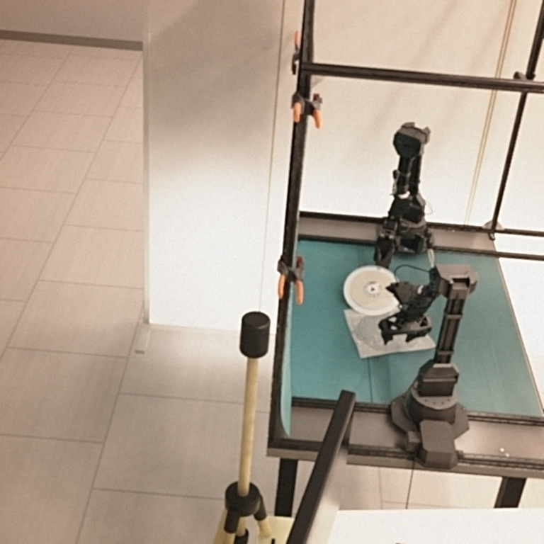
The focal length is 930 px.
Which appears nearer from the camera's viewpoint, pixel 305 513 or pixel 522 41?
pixel 305 513

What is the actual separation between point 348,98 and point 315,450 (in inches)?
58.76

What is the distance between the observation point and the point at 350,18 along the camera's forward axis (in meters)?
3.214

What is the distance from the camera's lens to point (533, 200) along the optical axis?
3566 millimetres

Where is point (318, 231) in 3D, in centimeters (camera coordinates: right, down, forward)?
(16.5, -14.5, 330.0)

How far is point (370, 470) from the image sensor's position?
3.350m

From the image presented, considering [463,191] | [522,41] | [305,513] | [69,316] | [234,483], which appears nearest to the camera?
[305,513]

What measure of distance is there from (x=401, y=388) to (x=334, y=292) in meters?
0.486

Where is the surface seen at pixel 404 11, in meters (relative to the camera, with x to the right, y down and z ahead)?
(0.457, -0.896, 3.193)

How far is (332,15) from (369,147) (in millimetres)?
523

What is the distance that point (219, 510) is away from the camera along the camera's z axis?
314.2 cm

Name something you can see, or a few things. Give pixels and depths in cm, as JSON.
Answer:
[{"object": "desk monitor", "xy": [315, 510], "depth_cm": 161.5}]

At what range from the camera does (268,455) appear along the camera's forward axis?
237.5cm

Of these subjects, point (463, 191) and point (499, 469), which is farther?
point (463, 191)

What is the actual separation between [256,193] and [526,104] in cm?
105.5

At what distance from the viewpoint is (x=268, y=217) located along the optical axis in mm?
3659

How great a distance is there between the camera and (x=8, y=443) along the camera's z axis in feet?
10.935

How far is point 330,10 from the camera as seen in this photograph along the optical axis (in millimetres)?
3201
